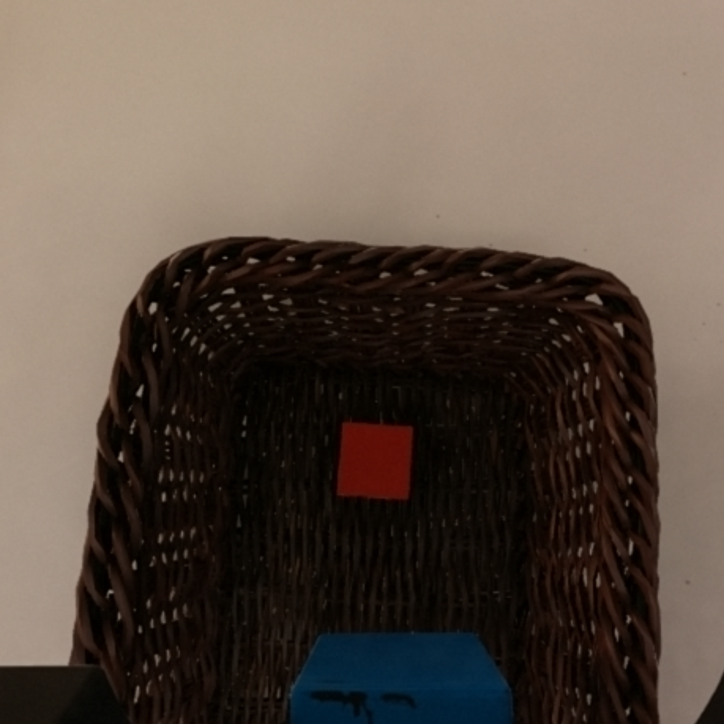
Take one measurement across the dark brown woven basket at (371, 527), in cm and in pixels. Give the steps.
Actual span ≈ 19.4 cm
Opposite edges: (88, 503), (657, 503)
Span in pixels = 657 − 88 = 569 px
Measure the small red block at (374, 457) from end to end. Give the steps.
Actual span ≈ 2.9 cm
Opposite edges: (372, 498), (377, 424)
Span in pixels = √((377 − 372)² + (498 − 424)²) = 74 px
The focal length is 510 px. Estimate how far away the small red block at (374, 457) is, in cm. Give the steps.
Depth = focal length × actual span ÷ span in pixels = 510 × 2.9 ÷ 74 = 20.0 cm
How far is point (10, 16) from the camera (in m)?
0.291
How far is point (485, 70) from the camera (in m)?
0.280
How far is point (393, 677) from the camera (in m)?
0.123
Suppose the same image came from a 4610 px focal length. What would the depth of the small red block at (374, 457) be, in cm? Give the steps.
Depth = focal length × actual span ÷ span in pixels = 4610 × 2.9 ÷ 74 = 180.7 cm
